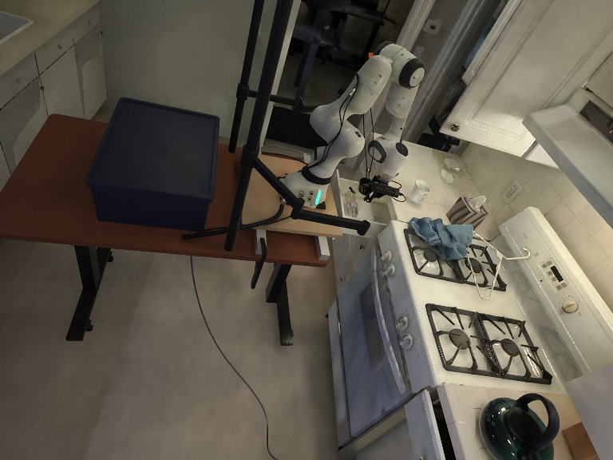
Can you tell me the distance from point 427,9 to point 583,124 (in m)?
1.896

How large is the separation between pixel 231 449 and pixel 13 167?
181.1 cm

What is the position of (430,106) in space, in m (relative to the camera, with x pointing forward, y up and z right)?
(3.084, 1.041, 1.047)

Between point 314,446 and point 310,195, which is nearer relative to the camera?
point 310,195

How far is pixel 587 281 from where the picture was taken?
54.06 inches

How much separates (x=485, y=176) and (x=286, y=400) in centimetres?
166.7

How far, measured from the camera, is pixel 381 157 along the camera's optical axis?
1.613m

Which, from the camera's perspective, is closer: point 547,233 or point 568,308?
point 568,308

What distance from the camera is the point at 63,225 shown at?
1.242 metres

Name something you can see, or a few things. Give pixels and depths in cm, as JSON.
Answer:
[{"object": "blue cloth", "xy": [443, 234], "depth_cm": 163.6}, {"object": "dark green kettle", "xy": [504, 446], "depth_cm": 101.4}, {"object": "burner grate", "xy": [429, 310], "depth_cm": 137.5}, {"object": "kitchenware", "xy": [515, 420], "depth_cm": 104.4}]

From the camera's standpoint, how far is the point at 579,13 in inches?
43.81

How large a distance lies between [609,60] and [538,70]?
208mm

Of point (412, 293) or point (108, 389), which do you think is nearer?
point (412, 293)

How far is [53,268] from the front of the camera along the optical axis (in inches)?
79.36

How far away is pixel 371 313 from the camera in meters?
1.663

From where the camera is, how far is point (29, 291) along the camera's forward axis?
1.897 m

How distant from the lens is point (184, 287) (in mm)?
2176

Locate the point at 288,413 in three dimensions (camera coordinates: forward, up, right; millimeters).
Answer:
(1863, -934, -92)
